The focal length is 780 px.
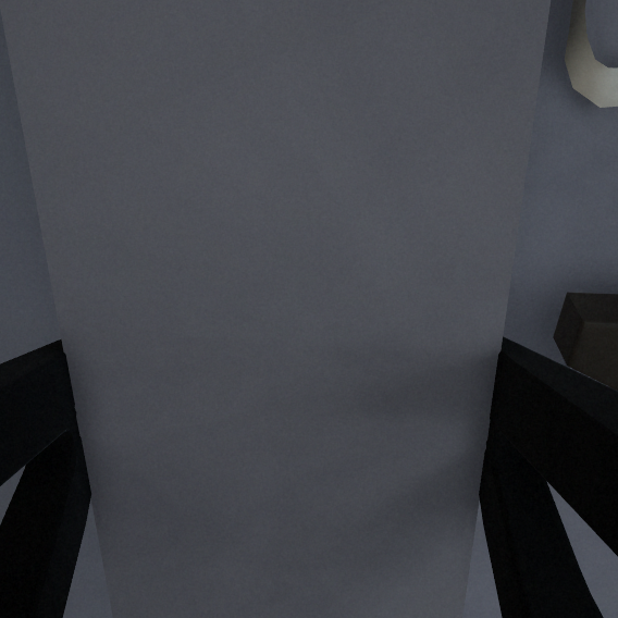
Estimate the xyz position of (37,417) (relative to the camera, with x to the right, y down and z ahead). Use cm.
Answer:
(-3.0, 1.2, 8.7)

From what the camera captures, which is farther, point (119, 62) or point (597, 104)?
point (597, 104)

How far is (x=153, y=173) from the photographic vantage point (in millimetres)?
84

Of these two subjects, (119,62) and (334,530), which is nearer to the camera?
(119,62)

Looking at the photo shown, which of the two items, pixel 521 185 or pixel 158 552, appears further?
pixel 158 552

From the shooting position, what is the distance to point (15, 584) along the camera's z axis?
89 mm

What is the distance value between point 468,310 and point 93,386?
47 millimetres

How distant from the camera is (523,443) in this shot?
0.281 ft

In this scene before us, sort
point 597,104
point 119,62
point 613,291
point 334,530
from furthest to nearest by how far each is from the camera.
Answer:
1. point 613,291
2. point 597,104
3. point 334,530
4. point 119,62

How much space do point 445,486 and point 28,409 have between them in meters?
0.055

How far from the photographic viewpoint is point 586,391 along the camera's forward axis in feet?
0.251

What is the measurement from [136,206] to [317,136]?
21 mm

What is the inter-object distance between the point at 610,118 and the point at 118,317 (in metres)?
0.095

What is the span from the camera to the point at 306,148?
0.082 m

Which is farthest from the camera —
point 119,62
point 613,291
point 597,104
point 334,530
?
point 613,291

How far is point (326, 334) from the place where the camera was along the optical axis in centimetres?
9.4

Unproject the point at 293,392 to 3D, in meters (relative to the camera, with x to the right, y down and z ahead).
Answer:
(-0.002, 0.010, 0.098)

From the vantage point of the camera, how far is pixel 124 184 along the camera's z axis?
0.084 metres

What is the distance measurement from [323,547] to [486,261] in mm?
49

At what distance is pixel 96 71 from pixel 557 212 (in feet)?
0.318

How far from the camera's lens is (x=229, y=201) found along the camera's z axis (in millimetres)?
85

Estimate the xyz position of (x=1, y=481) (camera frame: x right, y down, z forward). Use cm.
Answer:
(-3.1, 1.7, 7.8)

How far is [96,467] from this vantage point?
10.4 centimetres
